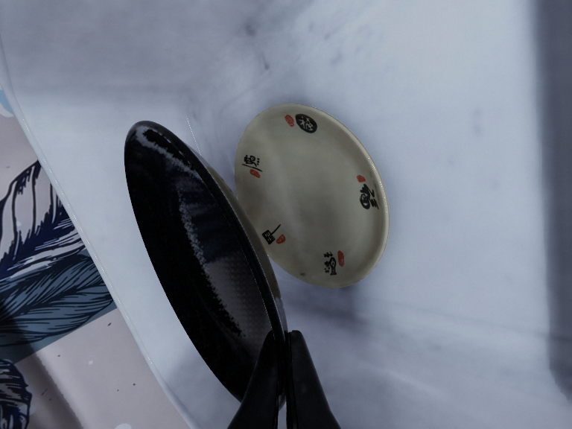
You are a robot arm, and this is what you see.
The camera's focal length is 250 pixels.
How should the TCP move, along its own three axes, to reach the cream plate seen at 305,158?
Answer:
1.7 centimetres right, 3.4 centimetres up and 13.4 centimetres forward.
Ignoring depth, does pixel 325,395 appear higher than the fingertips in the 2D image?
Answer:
No.
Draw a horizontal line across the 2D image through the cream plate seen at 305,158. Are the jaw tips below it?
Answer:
Yes.
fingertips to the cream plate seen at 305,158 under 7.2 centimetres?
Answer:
No.
